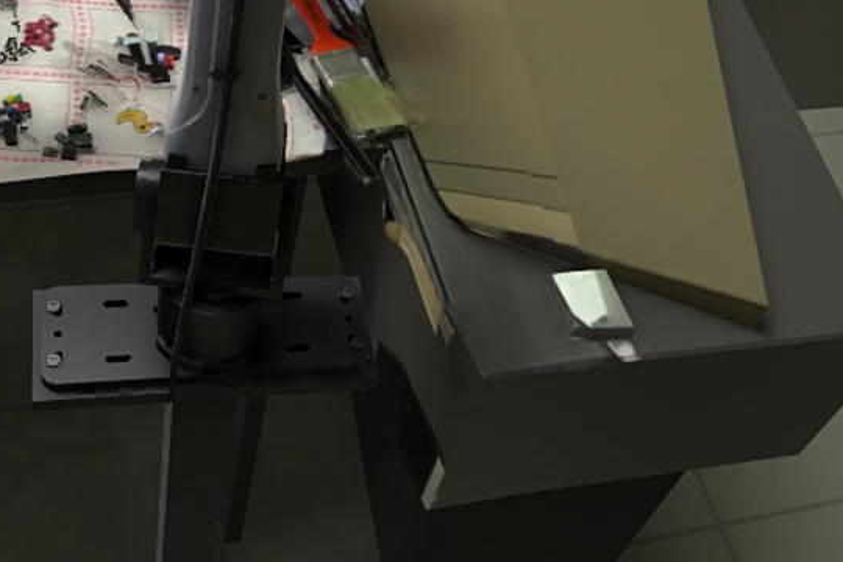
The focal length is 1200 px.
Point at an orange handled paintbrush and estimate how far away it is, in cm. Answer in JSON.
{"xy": [378, 103], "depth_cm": 90.6}
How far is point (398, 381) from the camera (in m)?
0.940
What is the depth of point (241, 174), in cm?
64.7
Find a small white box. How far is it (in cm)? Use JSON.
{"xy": [587, 292], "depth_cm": 82.9}
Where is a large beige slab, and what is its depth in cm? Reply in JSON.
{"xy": [759, 331], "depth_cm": 85.0}
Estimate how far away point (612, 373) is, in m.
0.826
